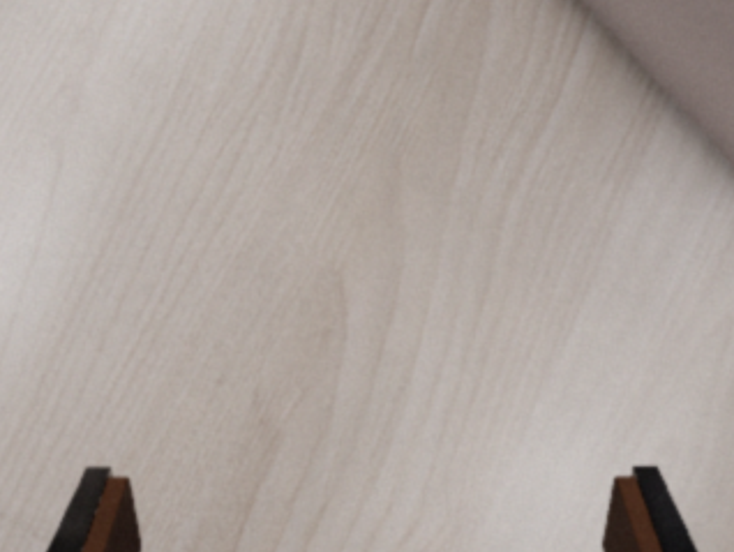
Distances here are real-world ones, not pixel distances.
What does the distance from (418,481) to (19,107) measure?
7.05 inches

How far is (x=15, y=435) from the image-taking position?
29.9cm

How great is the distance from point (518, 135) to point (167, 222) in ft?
0.403

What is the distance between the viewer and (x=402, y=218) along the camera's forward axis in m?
0.325

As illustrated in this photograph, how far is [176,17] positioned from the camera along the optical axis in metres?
0.331

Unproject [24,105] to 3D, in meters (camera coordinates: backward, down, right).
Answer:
(-0.320, -0.055, -0.112)

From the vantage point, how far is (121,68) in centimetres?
32.6

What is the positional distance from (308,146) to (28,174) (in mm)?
91

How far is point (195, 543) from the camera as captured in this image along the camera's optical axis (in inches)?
11.70

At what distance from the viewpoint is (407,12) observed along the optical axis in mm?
340

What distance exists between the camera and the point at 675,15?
1.010 ft

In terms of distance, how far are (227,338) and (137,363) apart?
0.030 m

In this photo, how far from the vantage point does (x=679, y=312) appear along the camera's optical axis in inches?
12.92

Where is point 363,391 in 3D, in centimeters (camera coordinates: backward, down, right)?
(-31.2, 3.8, -0.1)

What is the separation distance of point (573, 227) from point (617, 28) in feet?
0.229

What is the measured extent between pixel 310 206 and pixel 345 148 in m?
0.023

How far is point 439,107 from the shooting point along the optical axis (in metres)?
0.334

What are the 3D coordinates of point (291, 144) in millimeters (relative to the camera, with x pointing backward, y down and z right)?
(-326, -44, -25)
